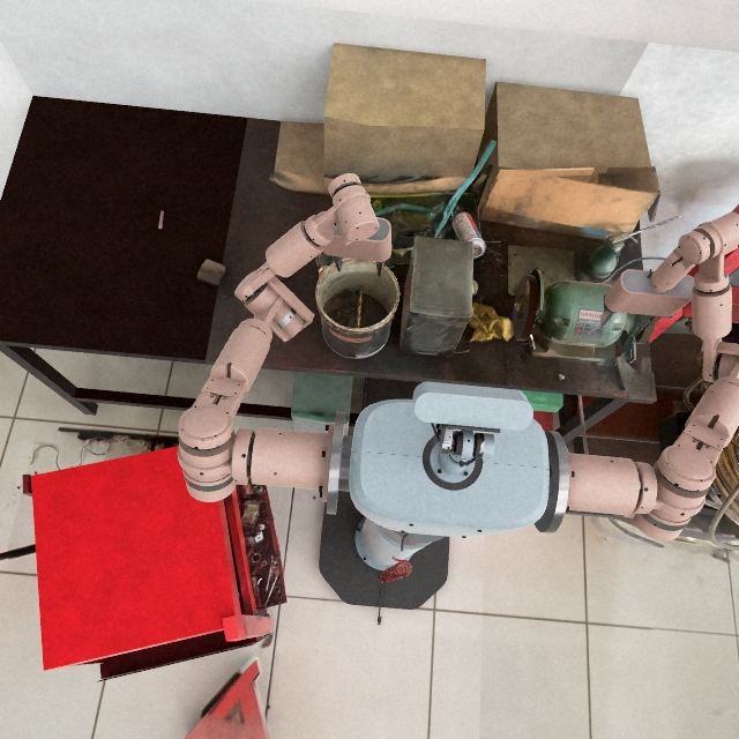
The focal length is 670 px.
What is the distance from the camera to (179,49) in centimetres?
169.3

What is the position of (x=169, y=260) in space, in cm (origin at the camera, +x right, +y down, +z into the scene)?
(-52.7, -28.7, 175.1)

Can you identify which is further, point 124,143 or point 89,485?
point 124,143

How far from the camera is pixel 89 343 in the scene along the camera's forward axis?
166.5cm

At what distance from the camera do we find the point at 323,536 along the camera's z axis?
7.535 feet

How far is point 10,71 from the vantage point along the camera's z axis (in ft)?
5.97

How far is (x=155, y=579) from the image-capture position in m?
1.44

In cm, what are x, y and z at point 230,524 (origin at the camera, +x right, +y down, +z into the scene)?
(-37.3, 41.7, 178.7)

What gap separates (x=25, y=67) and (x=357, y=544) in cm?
173.7

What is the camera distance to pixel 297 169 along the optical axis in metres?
1.86

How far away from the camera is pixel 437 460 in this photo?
3.289 feet

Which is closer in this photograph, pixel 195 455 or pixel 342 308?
pixel 195 455

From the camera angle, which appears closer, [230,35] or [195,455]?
[195,455]

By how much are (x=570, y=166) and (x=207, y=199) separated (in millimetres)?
954

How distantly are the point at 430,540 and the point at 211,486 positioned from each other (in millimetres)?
467

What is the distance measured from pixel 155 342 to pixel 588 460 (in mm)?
1094

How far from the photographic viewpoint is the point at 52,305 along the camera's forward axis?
5.556 ft
